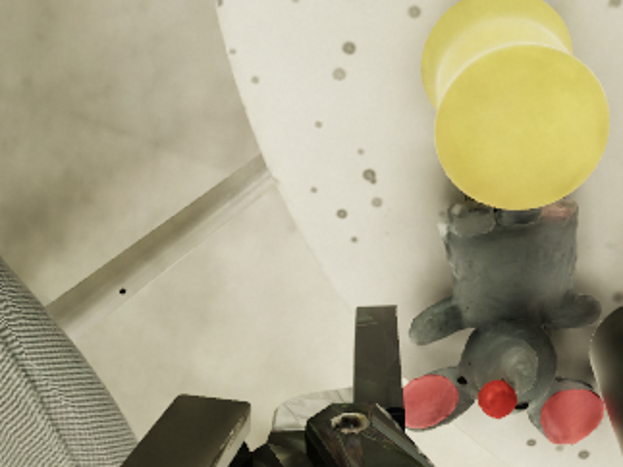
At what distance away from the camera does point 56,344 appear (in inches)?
16.10

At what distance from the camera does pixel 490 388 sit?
19.9cm

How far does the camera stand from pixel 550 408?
0.240 meters

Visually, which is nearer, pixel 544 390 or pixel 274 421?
pixel 274 421

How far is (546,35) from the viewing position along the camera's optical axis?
18.1cm

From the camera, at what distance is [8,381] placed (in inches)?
15.47

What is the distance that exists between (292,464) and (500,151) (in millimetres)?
73

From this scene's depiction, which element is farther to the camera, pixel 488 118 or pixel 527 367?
pixel 527 367

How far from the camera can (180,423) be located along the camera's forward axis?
11.4 cm

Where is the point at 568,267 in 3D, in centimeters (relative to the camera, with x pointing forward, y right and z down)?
(22.1, 6.2, 0.8)

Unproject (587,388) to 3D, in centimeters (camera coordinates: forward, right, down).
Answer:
(23.7, 7.2, 4.0)

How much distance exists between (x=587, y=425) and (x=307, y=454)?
0.483 feet

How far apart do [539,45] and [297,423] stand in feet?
0.272

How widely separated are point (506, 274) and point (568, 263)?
0.016 m

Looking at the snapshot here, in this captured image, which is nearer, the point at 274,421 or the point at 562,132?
the point at 274,421

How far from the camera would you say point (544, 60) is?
6.41 inches

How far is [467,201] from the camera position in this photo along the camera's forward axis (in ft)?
0.675
